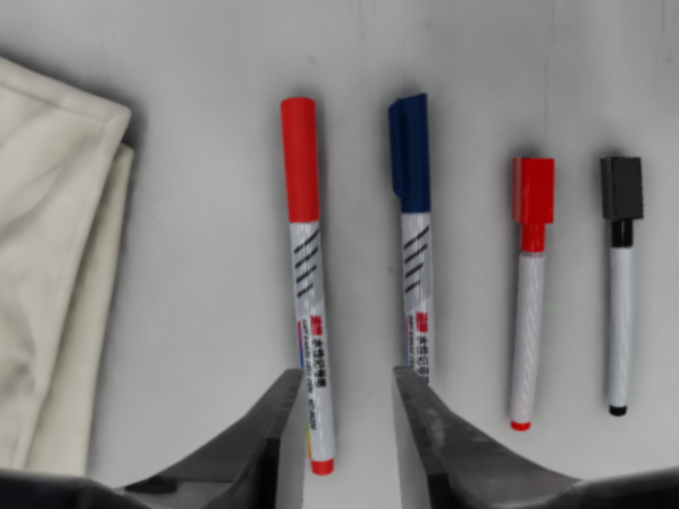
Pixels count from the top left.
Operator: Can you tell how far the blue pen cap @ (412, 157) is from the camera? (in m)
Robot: 0.18
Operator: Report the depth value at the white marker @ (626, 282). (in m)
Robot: 0.19
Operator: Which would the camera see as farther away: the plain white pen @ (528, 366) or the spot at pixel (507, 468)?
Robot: plain white pen @ (528, 366)
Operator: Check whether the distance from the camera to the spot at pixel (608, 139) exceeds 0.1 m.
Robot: yep
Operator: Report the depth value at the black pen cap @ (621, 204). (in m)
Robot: 0.18
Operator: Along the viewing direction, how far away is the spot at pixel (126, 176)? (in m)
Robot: 0.19
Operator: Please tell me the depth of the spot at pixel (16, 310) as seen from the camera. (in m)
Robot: 0.19
